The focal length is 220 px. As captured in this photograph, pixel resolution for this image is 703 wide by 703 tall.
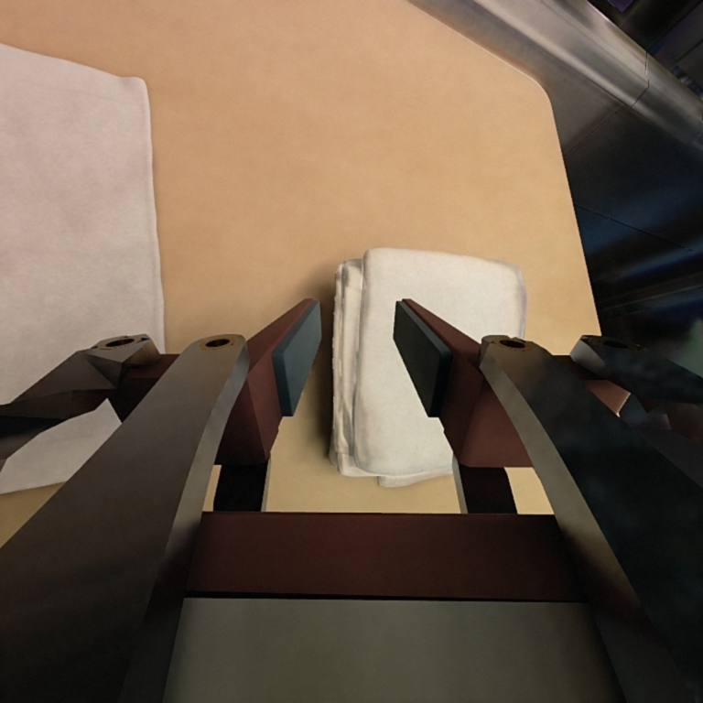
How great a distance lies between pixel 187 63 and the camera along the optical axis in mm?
202

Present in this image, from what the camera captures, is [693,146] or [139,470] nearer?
[139,470]

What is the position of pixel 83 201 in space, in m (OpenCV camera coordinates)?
(-0.187, -0.105, 0.153)

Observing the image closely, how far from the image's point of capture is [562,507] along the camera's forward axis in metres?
0.017

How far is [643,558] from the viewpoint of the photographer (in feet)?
0.040

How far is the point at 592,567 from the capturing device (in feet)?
0.045

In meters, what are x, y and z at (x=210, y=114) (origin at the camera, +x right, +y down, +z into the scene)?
(-0.129, -0.216, 0.200)

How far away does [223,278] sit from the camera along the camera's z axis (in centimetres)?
17.9

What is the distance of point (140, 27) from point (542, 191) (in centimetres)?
52.3

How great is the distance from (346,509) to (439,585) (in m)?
0.198

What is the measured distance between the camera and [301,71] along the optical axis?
0.243 metres

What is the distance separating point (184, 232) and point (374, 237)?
0.172 meters

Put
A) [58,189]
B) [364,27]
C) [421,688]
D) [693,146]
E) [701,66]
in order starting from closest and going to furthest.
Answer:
[421,688] → [58,189] → [364,27] → [701,66] → [693,146]

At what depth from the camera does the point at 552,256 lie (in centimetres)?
33.2

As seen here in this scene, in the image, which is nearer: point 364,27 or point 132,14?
point 132,14

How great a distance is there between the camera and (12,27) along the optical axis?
164 mm

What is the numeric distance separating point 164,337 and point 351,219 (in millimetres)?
199
